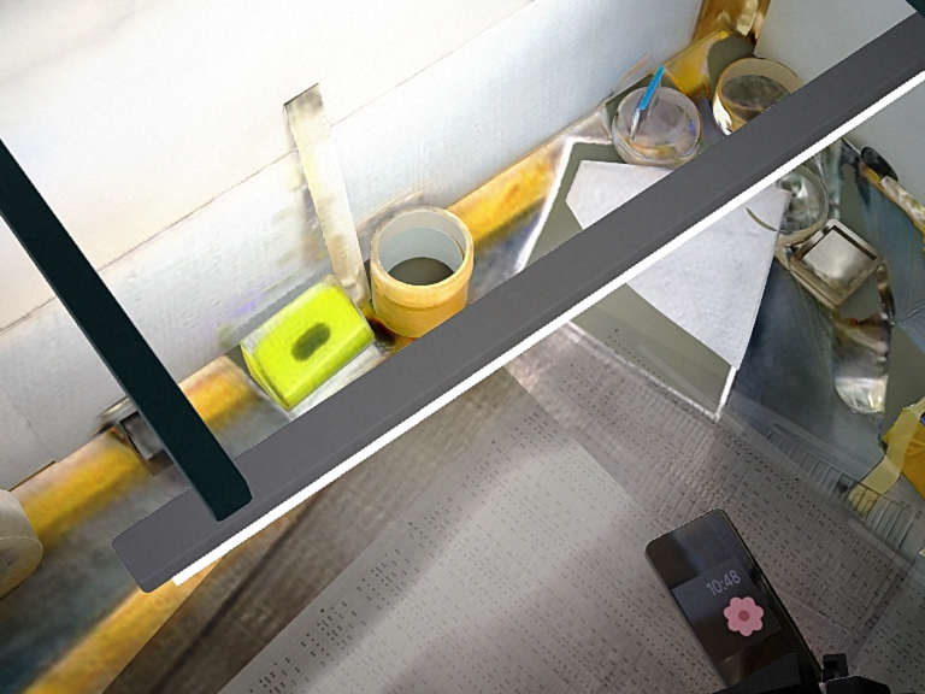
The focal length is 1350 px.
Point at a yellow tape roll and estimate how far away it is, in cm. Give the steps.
Pixel: (428, 298)
Opposite edges: (370, 257), (473, 257)
Apparent size = 473 - 370 = 103 px
Actual size ≈ 8.6 cm
Depth = focal length × actual size / apparent size = 1350 × 8.6 / 103 = 112.7 cm
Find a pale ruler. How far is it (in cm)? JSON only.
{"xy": [317, 143], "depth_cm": 99.5}
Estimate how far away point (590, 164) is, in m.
1.253
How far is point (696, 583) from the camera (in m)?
1.072
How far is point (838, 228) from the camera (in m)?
1.218
